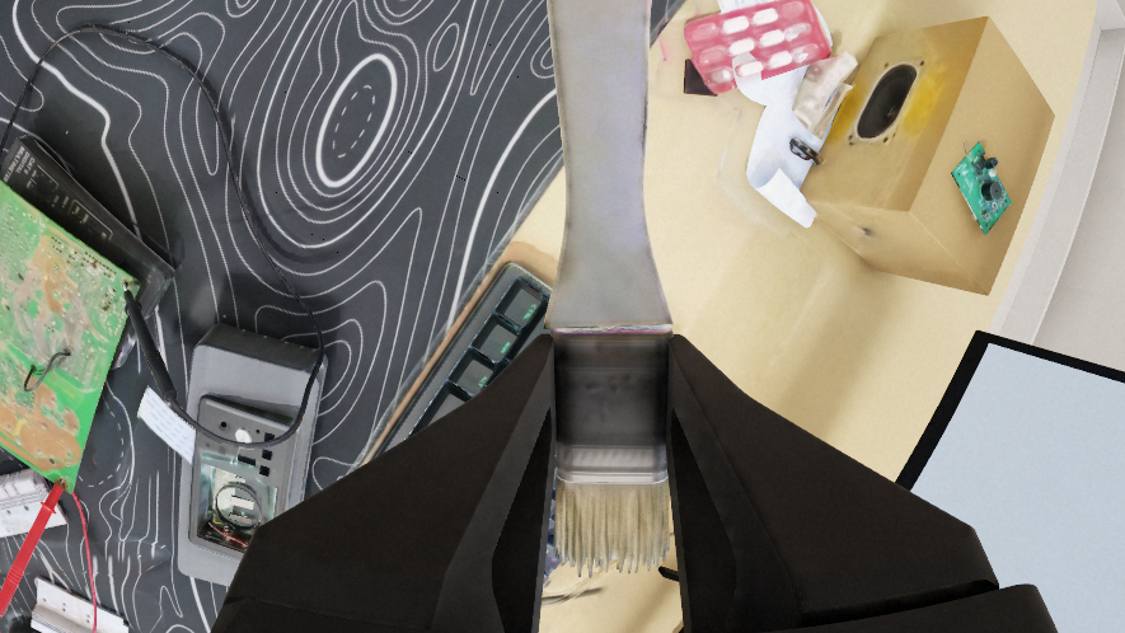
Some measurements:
Jaw opening for the red blister pack, in cm? Return JSON.
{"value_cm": 5.1}
